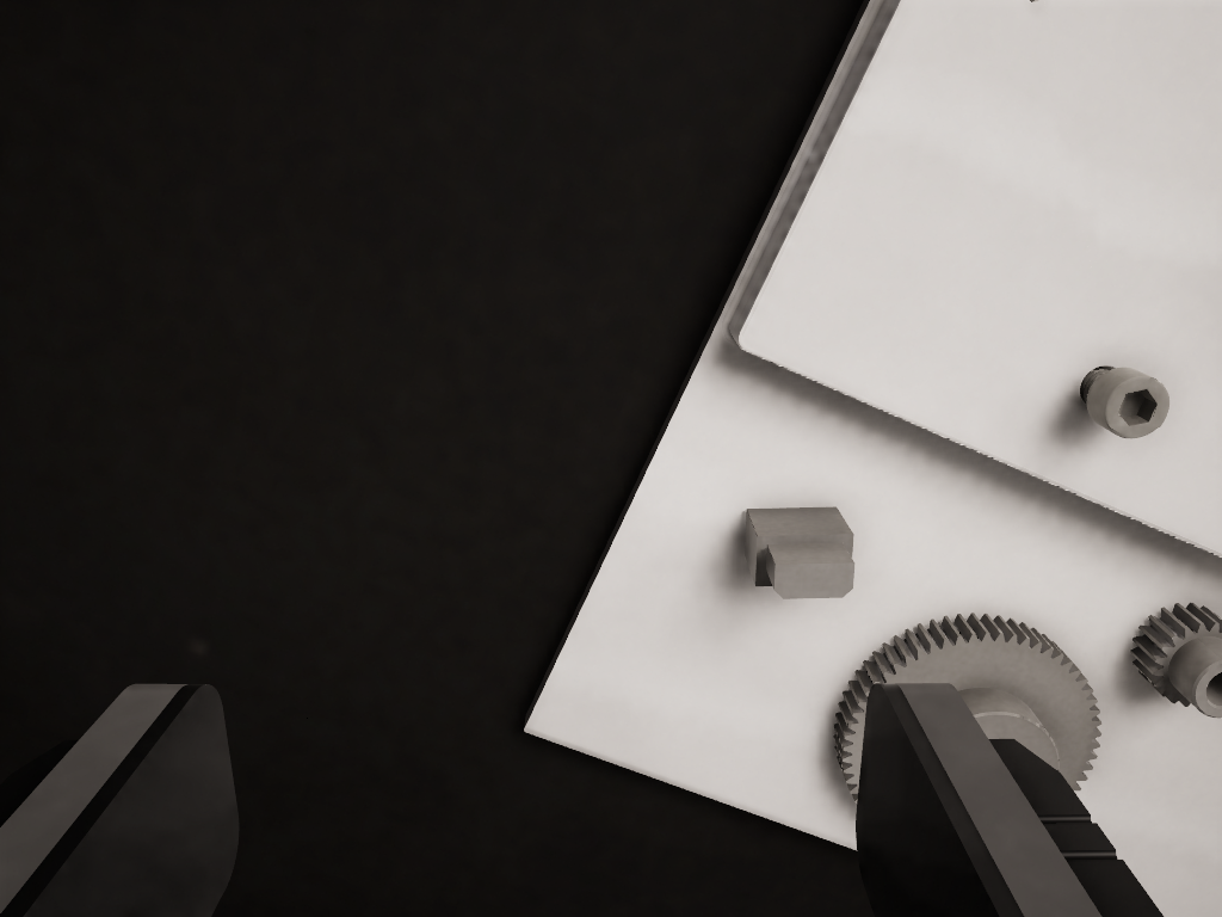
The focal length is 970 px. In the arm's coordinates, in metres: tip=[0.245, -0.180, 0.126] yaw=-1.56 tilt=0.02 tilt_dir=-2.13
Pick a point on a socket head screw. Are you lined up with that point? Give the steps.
Socket head screw: at (1127, 395)
Spot straight below the gripper: (572, 397)
Error right in the picture ≈ 0.111 m
Error up in the picture ≈ 0.009 m
Picture right, in the arm's axes = (cos(yaw), sin(yaw)) = (cos(-1.56), sin(-1.56)) = (0.011, -1.000)
Picture up, in the arm's axes = (-sin(yaw), cos(yaw)) = (1.000, 0.011)
Move = error right · picture right + error up · picture up = 0.111 · (0.011, -1.000) + 0.009 · (1.000, 0.011) = (0.010, -0.111) m
Goal = tip + move = (0.245, -0.180) + (0.010, -0.111) = (0.255, -0.291) m
Distance to move = √(0.010² + (-0.111)²) = 0.111 m
Lined up (within 0.02 m)? 0.111 ≥ 0.02, so no
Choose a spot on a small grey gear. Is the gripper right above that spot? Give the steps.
Small grey gear: at (1170, 644)
Spot straight below the gripper: (572, 397)
Error right in the picture ≈ 0.140 m
Error up in the picture ≈ -0.057 m
Picture right, in the arm's axes = (cos(yaw), sin(yaw)) = (cos(-1.56), sin(-1.56)) = (0.011, -1.000)
Picture up, in the arm's axes = (-sin(yaw), cos(yaw)) = (1.000, 0.011)
Move = error right · picture right + error up · picture up = 0.140 · (0.011, -1.000) + (-0.057) · (1.000, 0.011) = (-0.055, -0.141) m
Goal = tip + move = (0.245, -0.180) + (-0.055, -0.141) = (0.190, -0.321) m
Distance to move = √((-0.055)² + (-0.141)²) = 0.151 m
Lined up (within 0.02 m)? 0.151 ≥ 0.02, so no
